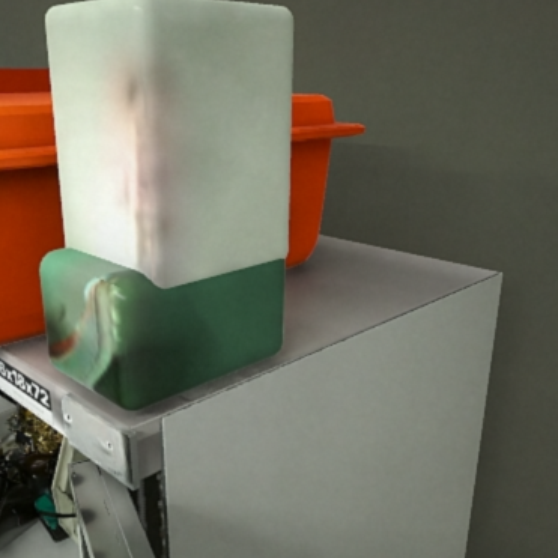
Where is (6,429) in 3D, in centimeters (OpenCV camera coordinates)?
(-44.7, 24.7, 104.8)

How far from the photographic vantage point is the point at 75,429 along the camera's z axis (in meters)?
0.380

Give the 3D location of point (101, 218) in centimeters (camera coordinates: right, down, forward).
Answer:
(-9.8, -3.3, 36.0)

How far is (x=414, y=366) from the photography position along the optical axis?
55.3cm

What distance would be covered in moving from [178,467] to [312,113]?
343 mm

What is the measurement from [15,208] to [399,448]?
365mm

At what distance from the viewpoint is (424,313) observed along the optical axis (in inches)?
21.52

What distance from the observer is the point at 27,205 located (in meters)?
0.419

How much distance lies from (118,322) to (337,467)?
0.794 feet

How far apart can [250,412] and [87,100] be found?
20.7 cm

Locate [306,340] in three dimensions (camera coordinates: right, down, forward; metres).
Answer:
(0.019, 0.044, 0.467)

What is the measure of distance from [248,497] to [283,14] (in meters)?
0.295

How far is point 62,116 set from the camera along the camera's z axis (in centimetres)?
36.7

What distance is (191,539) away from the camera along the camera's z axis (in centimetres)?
39.6

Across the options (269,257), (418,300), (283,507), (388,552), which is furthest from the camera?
(388,552)

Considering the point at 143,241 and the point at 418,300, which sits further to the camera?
the point at 418,300

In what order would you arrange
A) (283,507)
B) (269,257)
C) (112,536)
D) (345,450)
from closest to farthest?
(112,536), (269,257), (283,507), (345,450)

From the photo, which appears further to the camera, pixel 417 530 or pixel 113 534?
pixel 417 530

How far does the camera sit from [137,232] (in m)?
0.338

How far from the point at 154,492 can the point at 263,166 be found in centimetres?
19.8

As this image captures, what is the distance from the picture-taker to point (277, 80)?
374 millimetres

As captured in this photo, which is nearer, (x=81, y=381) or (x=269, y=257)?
(x=81, y=381)

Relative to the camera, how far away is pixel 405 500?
0.596 meters
